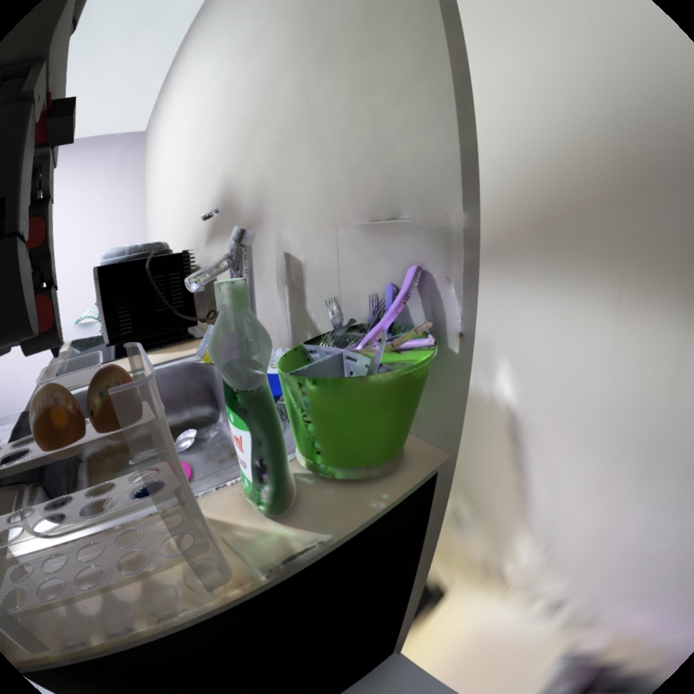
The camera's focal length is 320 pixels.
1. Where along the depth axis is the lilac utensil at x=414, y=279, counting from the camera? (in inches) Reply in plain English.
Depth: 14.0 inches.
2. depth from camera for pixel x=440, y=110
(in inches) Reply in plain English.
Depth: 11.1 inches.
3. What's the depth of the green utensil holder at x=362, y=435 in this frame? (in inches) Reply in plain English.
Around 12.9 inches.
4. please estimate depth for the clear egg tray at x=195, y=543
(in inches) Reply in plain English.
Roughly 7.7 inches from the viewpoint.
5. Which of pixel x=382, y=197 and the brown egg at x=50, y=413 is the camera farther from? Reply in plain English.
I think pixel x=382, y=197.
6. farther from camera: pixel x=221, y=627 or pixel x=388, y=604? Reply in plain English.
pixel x=388, y=604
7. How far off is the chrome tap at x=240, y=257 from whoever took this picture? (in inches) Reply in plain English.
Maybe 21.7 inches.
